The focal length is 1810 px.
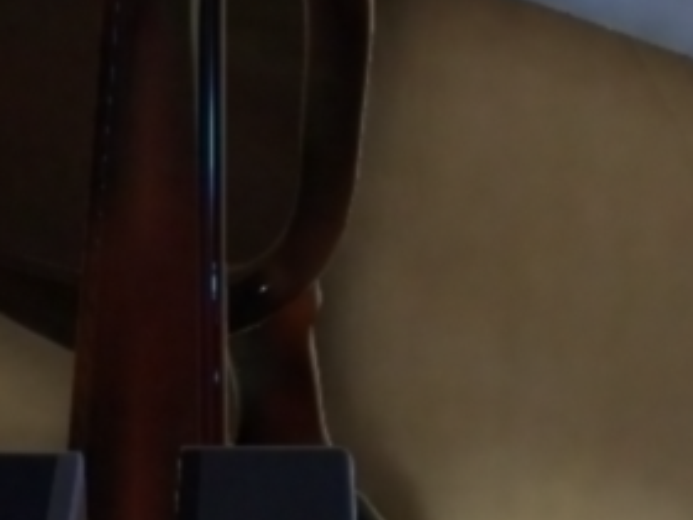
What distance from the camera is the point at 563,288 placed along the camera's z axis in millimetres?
150

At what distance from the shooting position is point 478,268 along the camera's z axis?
148mm

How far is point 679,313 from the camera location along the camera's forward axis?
0.15m

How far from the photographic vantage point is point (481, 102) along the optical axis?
141mm

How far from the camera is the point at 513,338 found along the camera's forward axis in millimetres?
152

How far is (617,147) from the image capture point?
0.470 feet

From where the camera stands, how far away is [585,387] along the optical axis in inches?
6.08

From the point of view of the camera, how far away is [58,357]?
0.498 ft

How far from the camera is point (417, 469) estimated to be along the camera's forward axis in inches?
6.23
